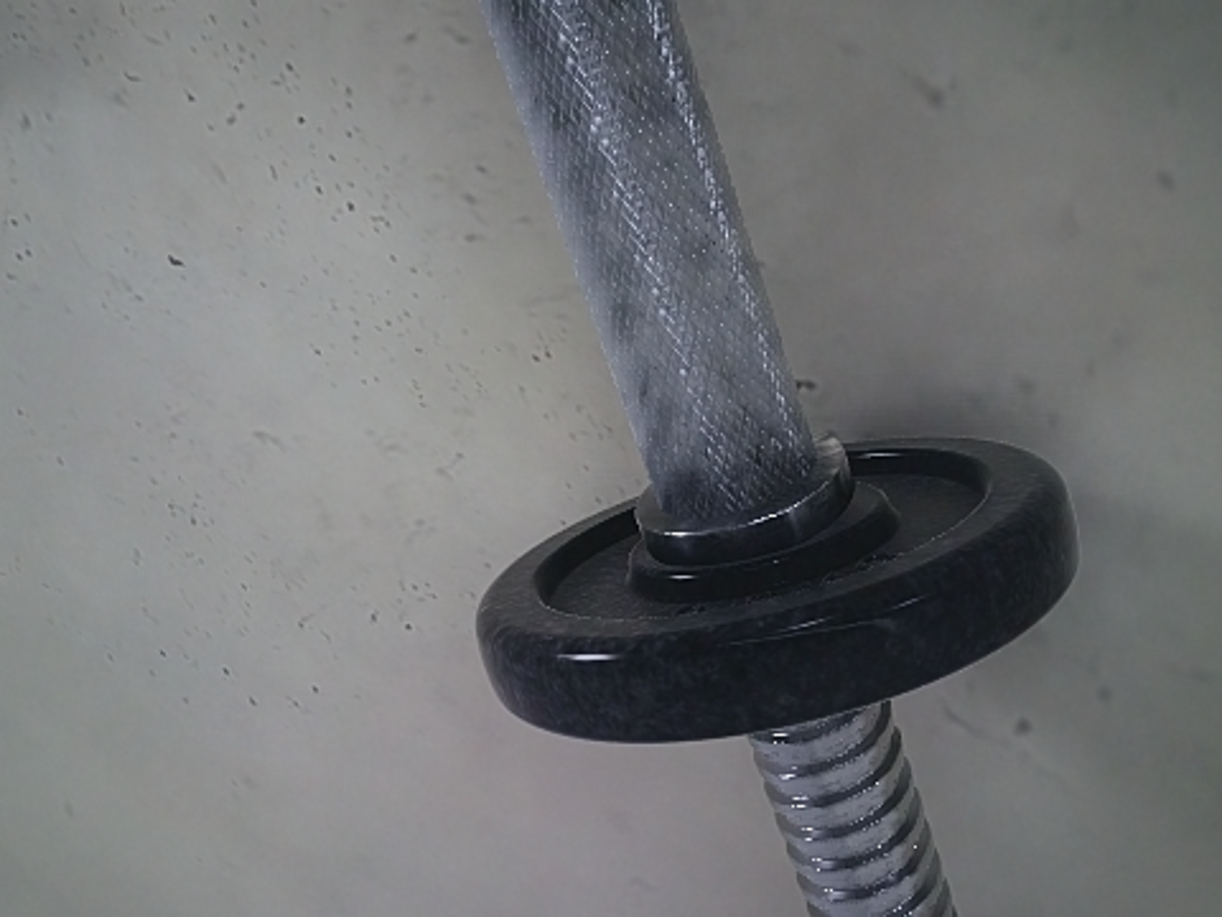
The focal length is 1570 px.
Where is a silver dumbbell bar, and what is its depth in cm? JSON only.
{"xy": [594, 70], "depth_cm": 20.8}
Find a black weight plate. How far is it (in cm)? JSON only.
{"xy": [650, 666], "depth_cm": 20.7}
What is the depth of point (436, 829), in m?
0.393
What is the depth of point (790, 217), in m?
0.270
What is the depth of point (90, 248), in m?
0.351
